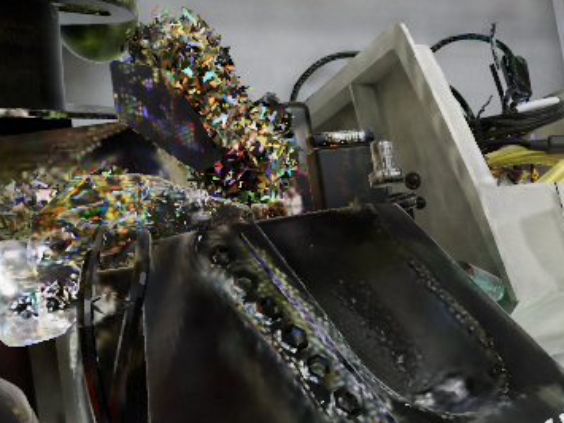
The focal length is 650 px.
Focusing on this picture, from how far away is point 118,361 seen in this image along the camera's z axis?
6.62 inches

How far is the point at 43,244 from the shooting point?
20.3 cm

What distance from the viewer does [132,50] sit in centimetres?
25.8

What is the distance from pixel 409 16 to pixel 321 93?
294 mm

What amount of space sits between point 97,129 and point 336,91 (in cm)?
13.5

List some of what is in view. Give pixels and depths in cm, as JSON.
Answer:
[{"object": "black cable", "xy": [528, 113], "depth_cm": 36.7}]

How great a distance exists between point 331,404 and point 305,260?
0.248 ft

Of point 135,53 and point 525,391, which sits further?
point 135,53

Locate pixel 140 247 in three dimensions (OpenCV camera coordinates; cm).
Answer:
(-3.7, 1.0, 17.8)

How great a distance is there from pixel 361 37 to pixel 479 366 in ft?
1.663

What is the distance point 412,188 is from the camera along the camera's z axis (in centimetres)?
29.3

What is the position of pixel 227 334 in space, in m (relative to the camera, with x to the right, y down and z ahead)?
(-0.013, 0.029, 0.158)

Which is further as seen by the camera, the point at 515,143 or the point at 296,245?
the point at 515,143

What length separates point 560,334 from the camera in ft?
1.025

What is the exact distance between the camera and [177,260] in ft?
0.569

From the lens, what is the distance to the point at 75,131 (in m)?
0.364

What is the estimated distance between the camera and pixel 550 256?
0.285 m

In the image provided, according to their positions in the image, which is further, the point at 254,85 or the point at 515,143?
the point at 254,85
